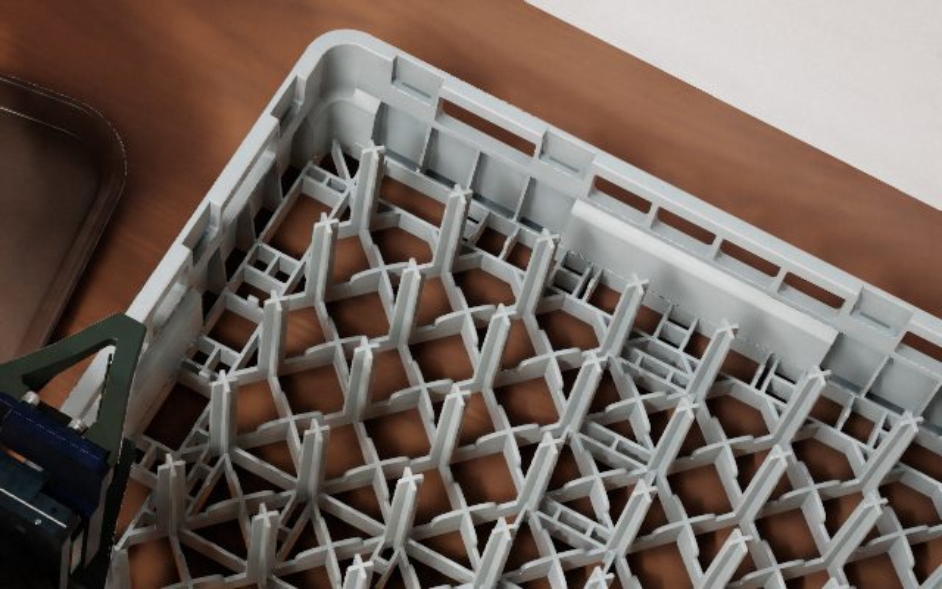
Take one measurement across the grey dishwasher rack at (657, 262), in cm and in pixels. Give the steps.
Real size: about 41.5 cm
Opposite edges: (128, 309), (918, 309)
Size in the image = 918 - 128 = 790 px
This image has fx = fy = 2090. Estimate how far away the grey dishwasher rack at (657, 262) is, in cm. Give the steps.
Depth = focal length * real size / size in the image = 2090 * 41.5 / 790 = 109.8 cm
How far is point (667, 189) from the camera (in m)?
1.126
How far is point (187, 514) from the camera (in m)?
1.094
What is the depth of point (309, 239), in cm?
120.1
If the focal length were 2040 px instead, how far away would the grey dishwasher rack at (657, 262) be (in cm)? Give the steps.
Depth = focal length * real size / size in the image = 2040 * 41.5 / 790 = 107.2 cm
